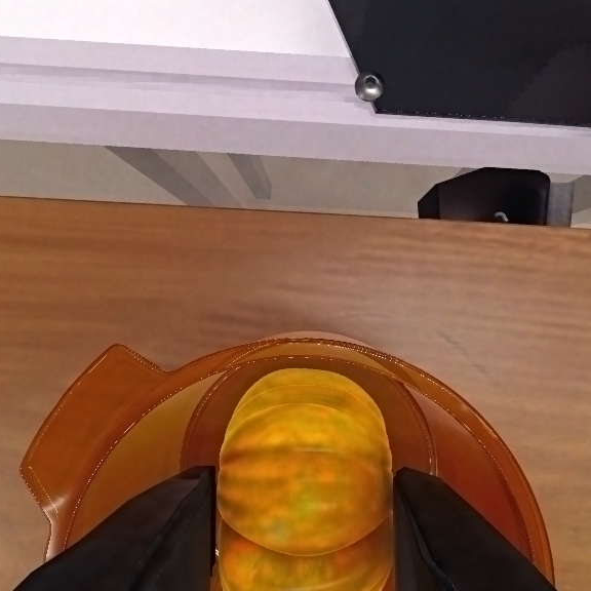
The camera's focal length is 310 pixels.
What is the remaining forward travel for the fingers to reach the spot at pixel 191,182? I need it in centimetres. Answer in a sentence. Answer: Ignoring sideways offset, the spot at pixel 191,182 is ahead of the fingertips along the approach axis by 25.6 cm.
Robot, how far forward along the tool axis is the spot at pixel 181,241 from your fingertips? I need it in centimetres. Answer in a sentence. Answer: Along where the gripper points, the separation between its tips and the spot at pixel 181,241 is 1.9 cm.
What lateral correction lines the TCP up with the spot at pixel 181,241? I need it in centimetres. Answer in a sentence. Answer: To be in line with the spot at pixel 181,241, the fingertips should slide 3.8 cm left.
